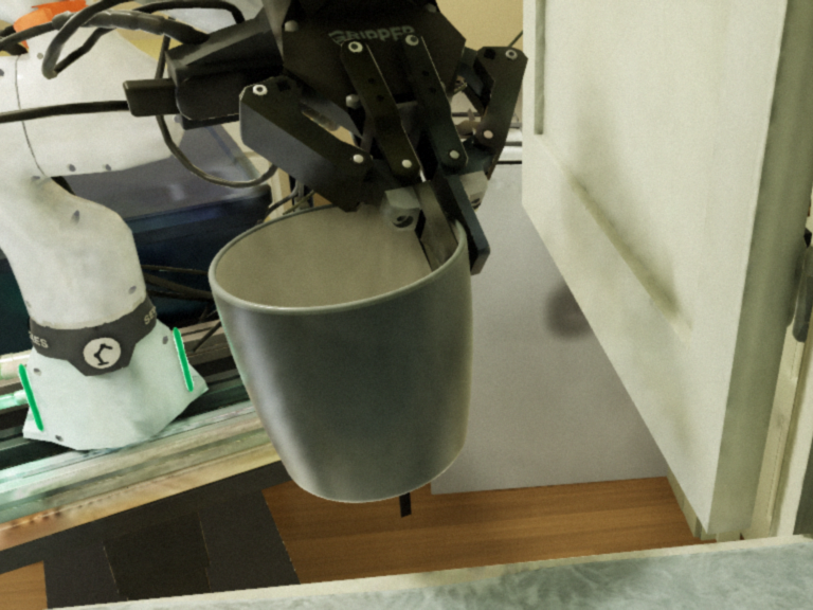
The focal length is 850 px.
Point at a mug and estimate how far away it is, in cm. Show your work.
Location: (340, 375)
Edge pixels: (235, 363), (473, 341)
Span in the image = √((473 − 235)² + (363 − 341)²) = 239 px
Real span ≈ 9.0 cm
Distance = focal length × real span ÷ span in the image = 850 × 9.0 ÷ 239 = 32.0 cm
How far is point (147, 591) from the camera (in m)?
0.982
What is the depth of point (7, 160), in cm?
74.3
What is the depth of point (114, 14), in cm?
42.1
